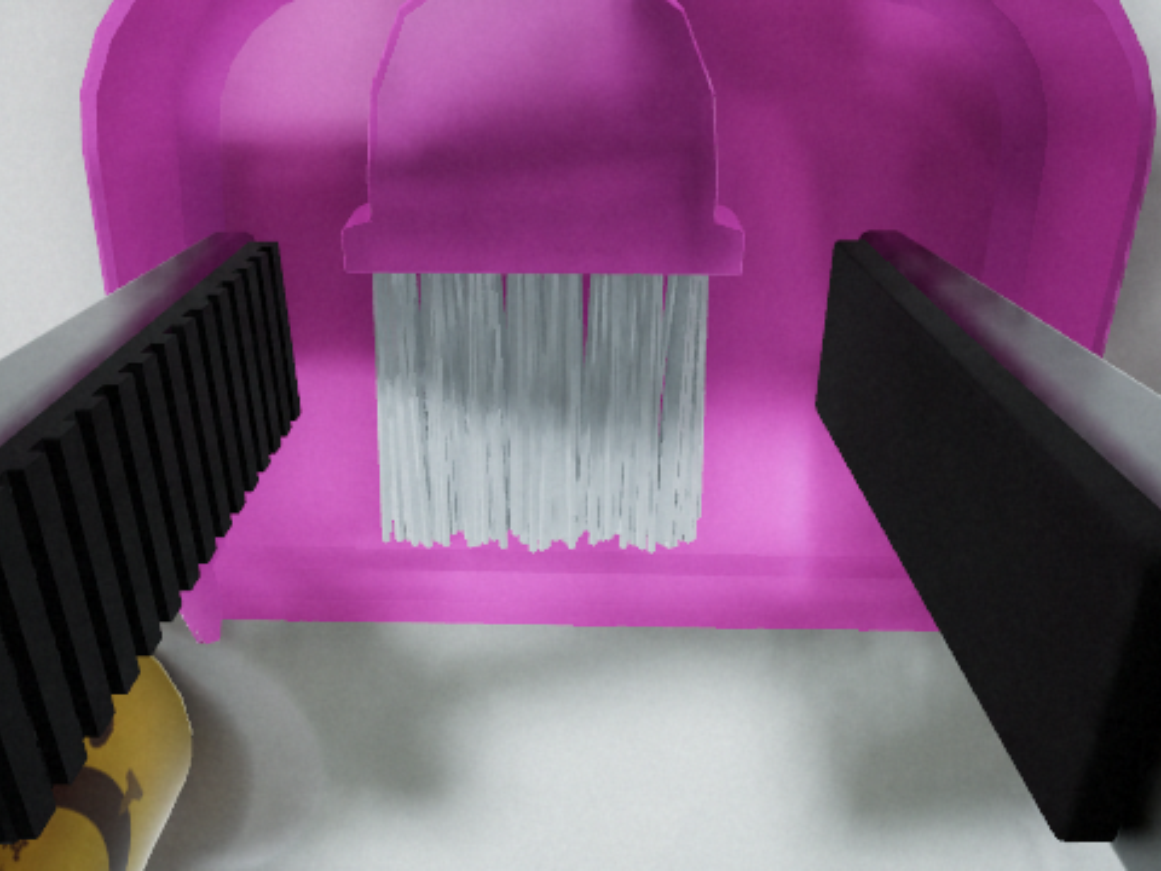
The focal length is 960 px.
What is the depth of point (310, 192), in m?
0.133
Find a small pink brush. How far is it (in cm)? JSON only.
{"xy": [477, 185], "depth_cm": 11.9}
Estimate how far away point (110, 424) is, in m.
0.065
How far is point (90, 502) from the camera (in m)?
0.063
